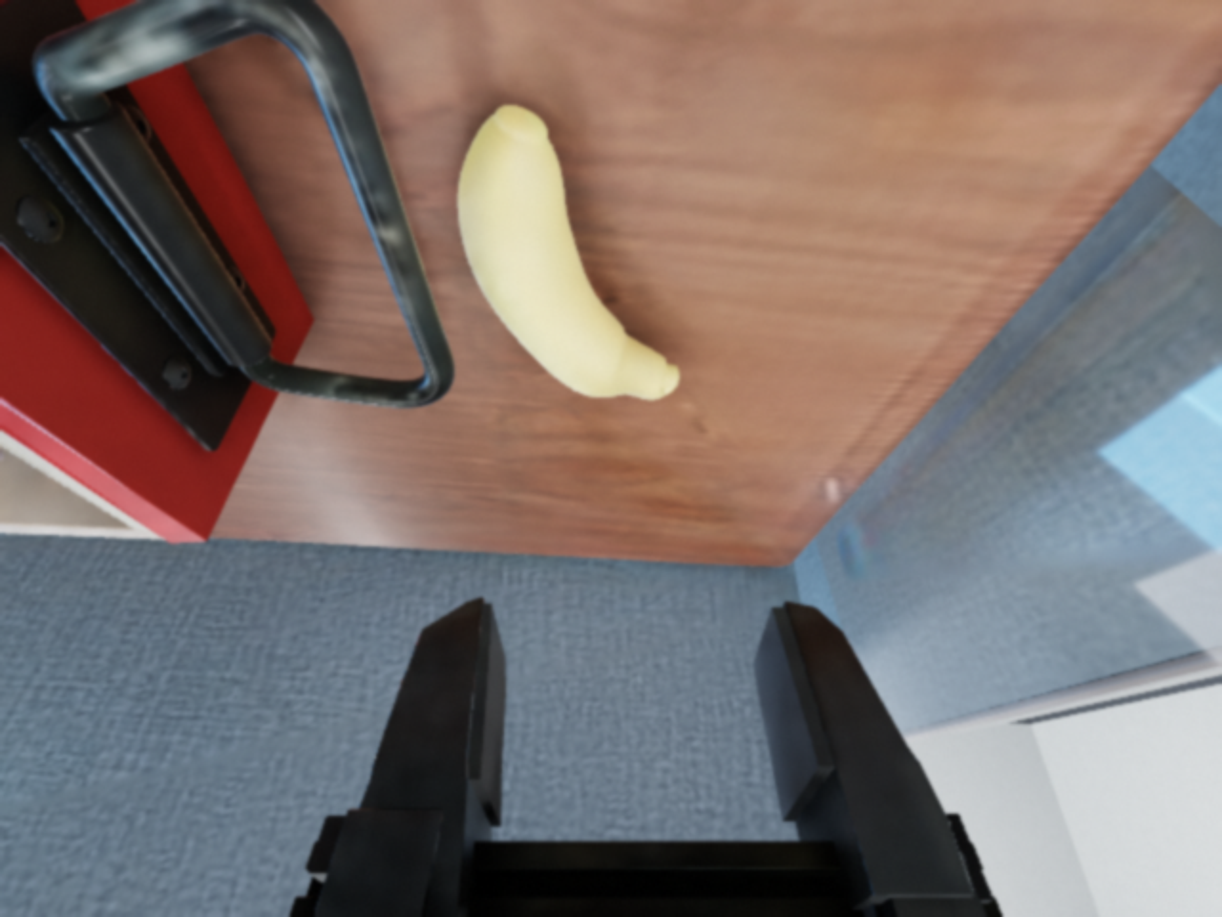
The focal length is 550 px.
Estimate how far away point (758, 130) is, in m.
0.137
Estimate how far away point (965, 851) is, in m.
0.081
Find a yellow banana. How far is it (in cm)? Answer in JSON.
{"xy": [506, 197], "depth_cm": 12.4}
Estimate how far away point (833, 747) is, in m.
0.084
